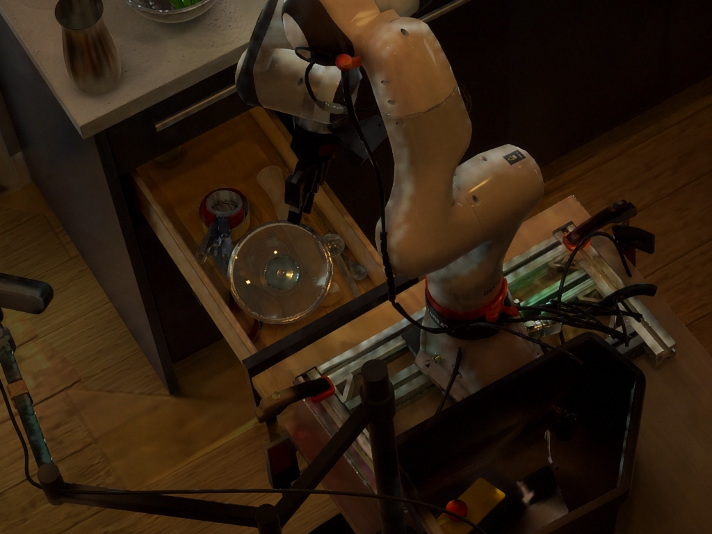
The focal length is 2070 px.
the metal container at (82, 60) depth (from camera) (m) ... 3.2
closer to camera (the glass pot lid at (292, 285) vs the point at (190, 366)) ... glass pot lid at (292, 285)
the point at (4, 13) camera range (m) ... 3.4
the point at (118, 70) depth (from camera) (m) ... 3.3
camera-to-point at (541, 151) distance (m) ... 4.1
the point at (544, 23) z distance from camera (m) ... 3.8
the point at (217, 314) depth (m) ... 3.4
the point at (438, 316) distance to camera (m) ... 3.0
